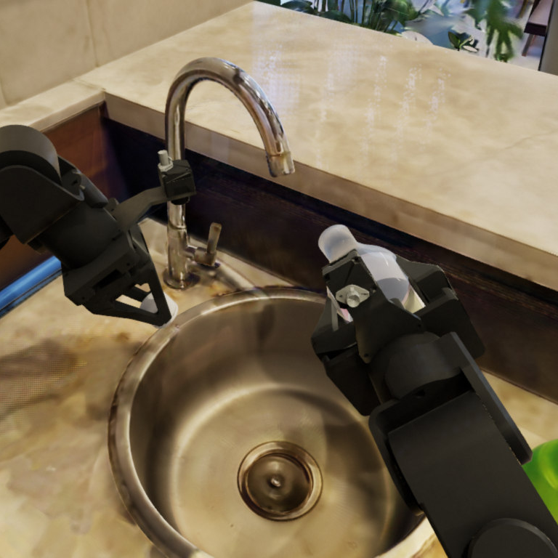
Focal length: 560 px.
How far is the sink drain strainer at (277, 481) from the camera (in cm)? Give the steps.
Actual size ~ 8.2 cm
Edge pixels: (256, 460), (300, 504)
Size in pixels = sqrt((300 - 256)**2 + (504 - 460)**2) = 62 px
Distance = focal length * actual size / size in pixels = 560 * 8.2 / 62 = 74.1 cm
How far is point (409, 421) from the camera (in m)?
0.353
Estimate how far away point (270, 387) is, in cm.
83.7
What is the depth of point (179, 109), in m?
0.604
